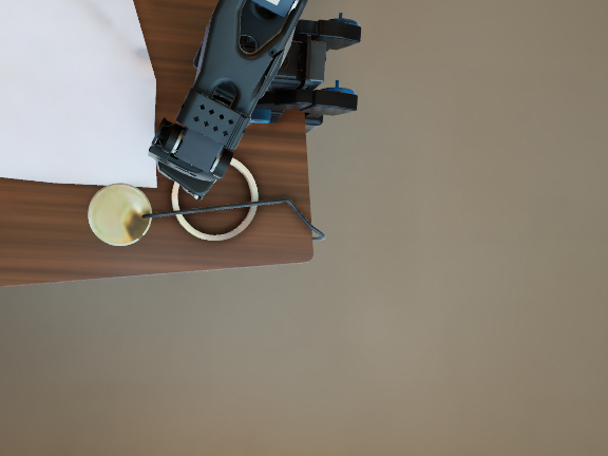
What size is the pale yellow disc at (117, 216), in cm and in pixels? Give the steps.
Real size ≈ 6.5 cm
Edge pixels: (98, 236), (142, 192)
Size in pixels = √((142 − 98)² + (236 − 192)²) = 62 px
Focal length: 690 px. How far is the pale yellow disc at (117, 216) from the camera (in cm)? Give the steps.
Depth = focal length × real size ÷ size in pixels = 690 × 6.5 ÷ 62 = 72.3 cm
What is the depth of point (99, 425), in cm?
145.6
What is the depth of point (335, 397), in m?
1.538
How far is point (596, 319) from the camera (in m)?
1.641
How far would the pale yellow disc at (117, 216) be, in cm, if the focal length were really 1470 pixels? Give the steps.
Depth = focal length × real size ÷ size in pixels = 1470 × 6.5 ÷ 62 = 154.1 cm
